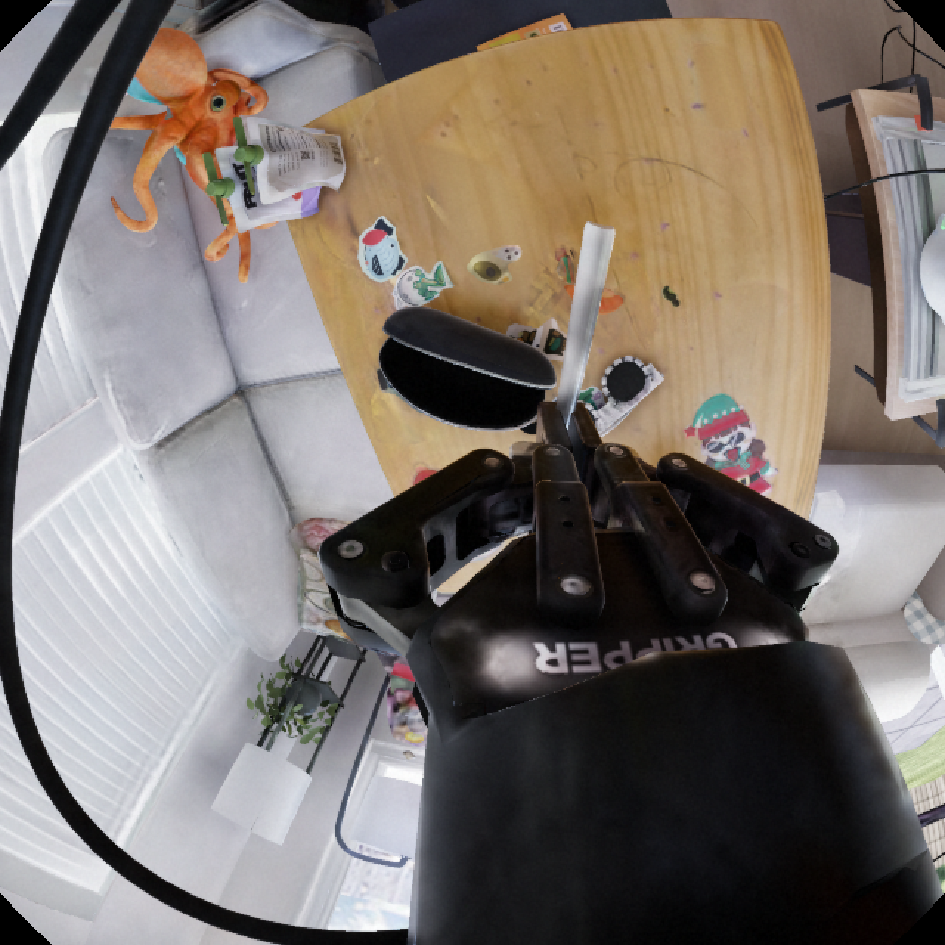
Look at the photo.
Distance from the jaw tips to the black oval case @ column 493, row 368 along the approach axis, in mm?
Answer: It's 173 millimetres.
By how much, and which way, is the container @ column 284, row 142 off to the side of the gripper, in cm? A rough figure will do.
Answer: It comes to 19 centimetres to the left.
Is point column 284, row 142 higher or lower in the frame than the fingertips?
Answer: In the frame, point column 284, row 142 appears higher than the fingertips.
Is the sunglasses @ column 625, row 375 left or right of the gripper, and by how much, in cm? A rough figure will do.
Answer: Just about 10 centimetres to the right.
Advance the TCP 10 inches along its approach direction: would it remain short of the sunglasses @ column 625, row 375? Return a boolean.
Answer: false
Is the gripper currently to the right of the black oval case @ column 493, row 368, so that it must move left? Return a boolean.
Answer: true
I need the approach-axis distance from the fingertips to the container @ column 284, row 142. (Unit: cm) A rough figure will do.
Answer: 20 centimetres or so.
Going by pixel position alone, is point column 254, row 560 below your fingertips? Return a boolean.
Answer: True.
